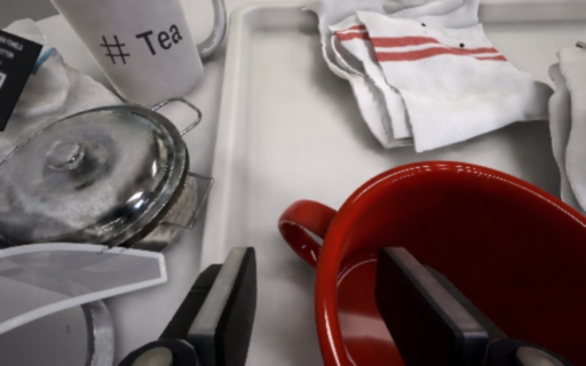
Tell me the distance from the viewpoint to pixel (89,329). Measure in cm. Approximately 11 centimeters.
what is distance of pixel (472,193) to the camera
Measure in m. Around 0.09 meters.
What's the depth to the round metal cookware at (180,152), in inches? About 6 inches from the camera.
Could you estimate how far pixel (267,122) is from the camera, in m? It's roughly 0.20 meters from the lens.
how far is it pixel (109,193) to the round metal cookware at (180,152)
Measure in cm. Just about 4 centimeters.
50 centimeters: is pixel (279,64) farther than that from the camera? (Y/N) N.
